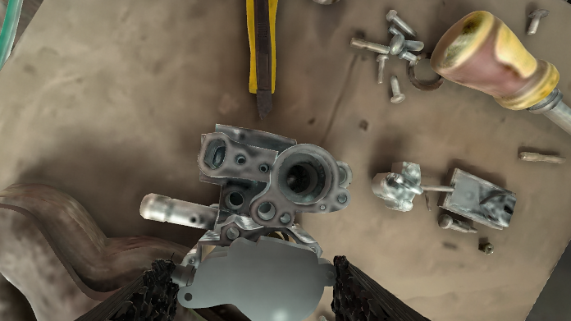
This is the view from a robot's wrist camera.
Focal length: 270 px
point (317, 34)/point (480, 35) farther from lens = point (317, 34)
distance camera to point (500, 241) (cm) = 17
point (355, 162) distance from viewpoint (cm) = 16
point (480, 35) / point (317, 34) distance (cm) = 8
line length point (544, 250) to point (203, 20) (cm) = 25
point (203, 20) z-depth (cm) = 16
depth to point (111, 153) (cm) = 15
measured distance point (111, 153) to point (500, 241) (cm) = 24
